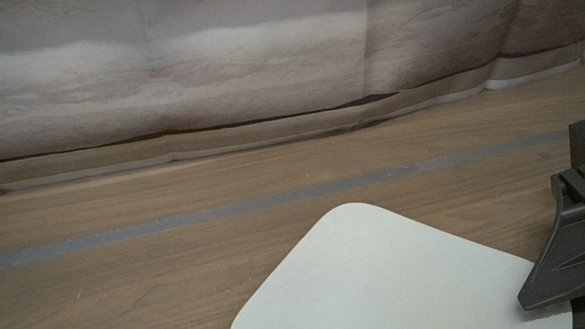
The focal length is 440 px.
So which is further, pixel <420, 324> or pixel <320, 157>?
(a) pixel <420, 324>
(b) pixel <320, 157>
b
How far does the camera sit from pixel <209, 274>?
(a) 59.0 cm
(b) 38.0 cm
b
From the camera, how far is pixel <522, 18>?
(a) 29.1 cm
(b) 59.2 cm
b
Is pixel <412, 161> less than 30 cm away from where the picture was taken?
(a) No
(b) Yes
a
